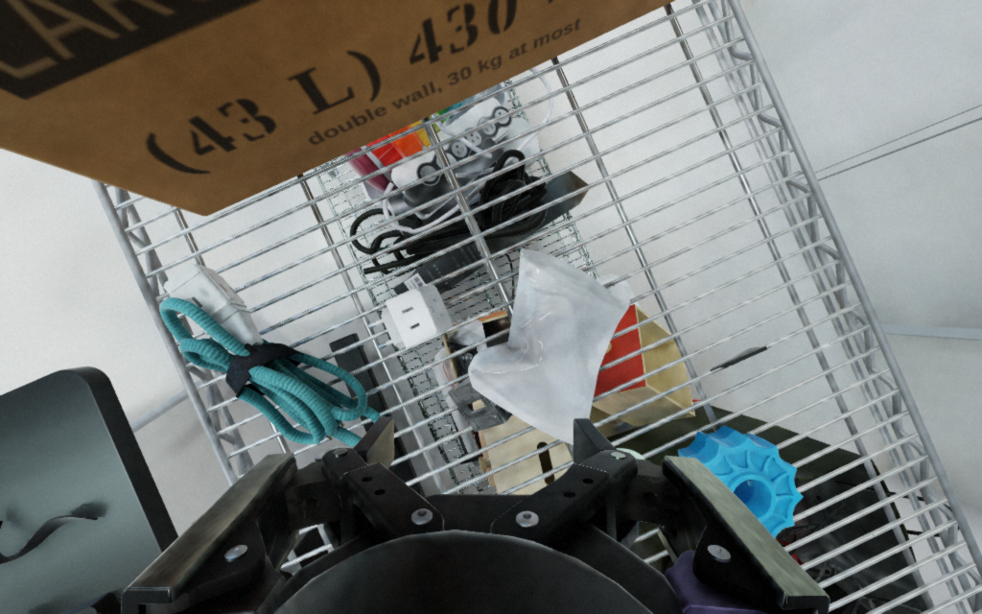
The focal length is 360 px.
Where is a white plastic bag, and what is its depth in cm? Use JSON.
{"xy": [545, 376], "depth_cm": 24.4}
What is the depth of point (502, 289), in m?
0.295
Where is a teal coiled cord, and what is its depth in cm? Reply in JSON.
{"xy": [234, 322], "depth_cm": 24.8}
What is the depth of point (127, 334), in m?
0.976
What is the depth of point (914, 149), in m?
0.720
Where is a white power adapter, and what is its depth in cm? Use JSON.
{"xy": [426, 305], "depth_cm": 25.5}
